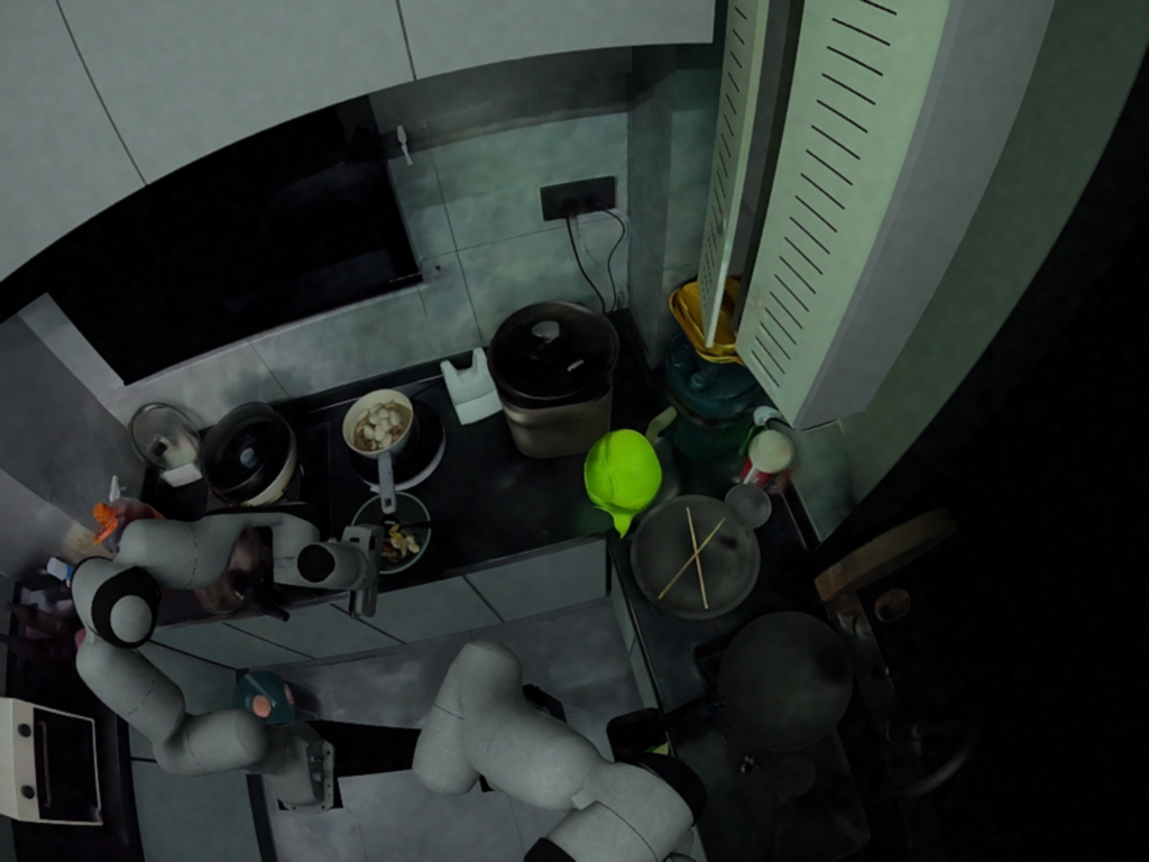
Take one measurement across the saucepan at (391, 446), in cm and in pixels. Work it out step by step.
Real size ≈ 15.7 cm
Endpoints: (364, 461), (419, 432)
Size in pixels = √((419 − 364)² + (461 − 432)²) = 62 px
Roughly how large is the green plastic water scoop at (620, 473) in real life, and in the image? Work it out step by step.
Real size ≈ 19.9 cm
Endpoints: (595, 442), (648, 506)
Size in pixels = √((648 − 595)² + (506 − 442)²) = 83 px
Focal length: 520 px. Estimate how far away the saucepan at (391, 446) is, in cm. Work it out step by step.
Depth = focal length × real size ÷ size in pixels = 520 × 15.7 ÷ 62 = 131.7 cm
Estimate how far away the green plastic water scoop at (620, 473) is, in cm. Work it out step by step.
Depth = focal length × real size ÷ size in pixels = 520 × 19.9 ÷ 83 = 124.7 cm
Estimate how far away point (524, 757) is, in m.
0.466
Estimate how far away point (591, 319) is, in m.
1.204
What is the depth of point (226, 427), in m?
1.242
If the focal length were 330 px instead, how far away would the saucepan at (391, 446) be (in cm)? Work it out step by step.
Depth = focal length × real size ÷ size in pixels = 330 × 15.7 ÷ 62 = 83.6 cm
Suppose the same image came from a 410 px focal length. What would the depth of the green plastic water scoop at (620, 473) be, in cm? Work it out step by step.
Depth = focal length × real size ÷ size in pixels = 410 × 19.9 ÷ 83 = 98.3 cm
